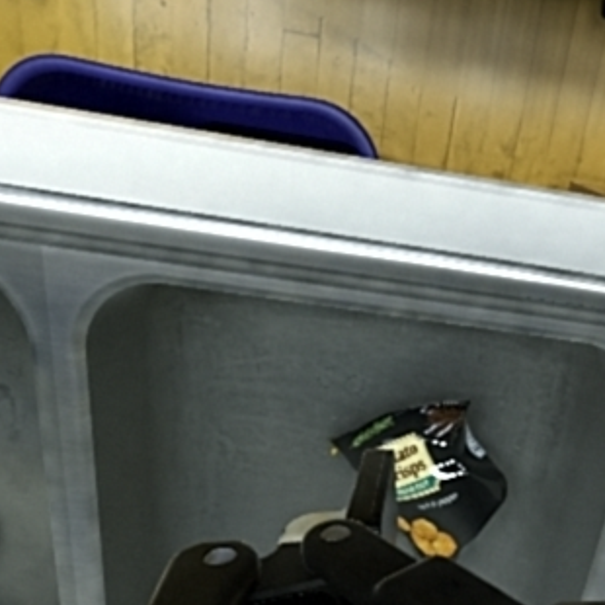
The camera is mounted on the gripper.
Input: Where along the depth axis is pixel (404, 0), counting from the camera, in centimetres?
Output: approximately 114.2 centimetres
Input: How far would I have to move to get from pixel (508, 16) to pixel (373, 471) in a straight line, in centimetres?
Output: approximately 114.6 centimetres
Input: the depth at pixel (231, 289), in centimetres?
Output: approximately 40.3 centimetres
Input: Tell me the distance between pixel (231, 289) and pixel (404, 0). Report lengths in centimetres.
Output: approximately 90.3 centimetres
Input: I need to know: is pixel (508, 16) nearer the camera than pixel (26, 483) is?
Output: no
Input: From the camera, how far is pixel (373, 471), in centimetres?
Output: approximately 13.7 centimetres
